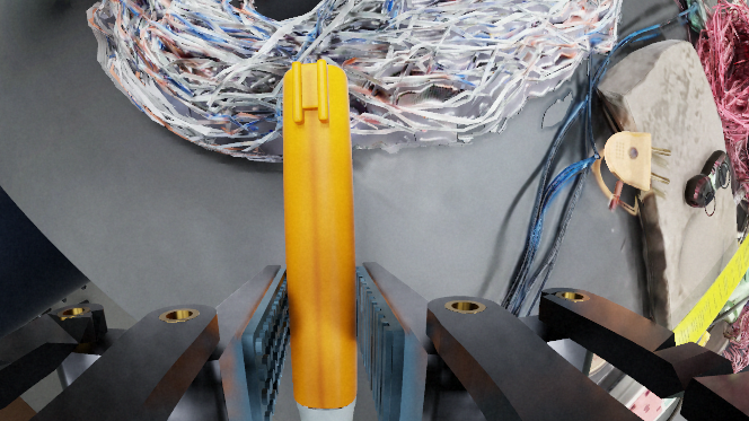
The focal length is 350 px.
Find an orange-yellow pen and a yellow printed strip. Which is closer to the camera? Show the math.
Orange-yellow pen: at (322, 334), depth ≈ 10.0 cm
Yellow printed strip: at (686, 322), depth ≈ 15.5 cm
Depths: 10.0 < 15.5
Closer to the camera: orange-yellow pen
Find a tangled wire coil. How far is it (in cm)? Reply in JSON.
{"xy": [485, 15], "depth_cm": 12.1}
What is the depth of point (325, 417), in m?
0.106
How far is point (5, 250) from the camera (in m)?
0.208
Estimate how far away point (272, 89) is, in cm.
14.5
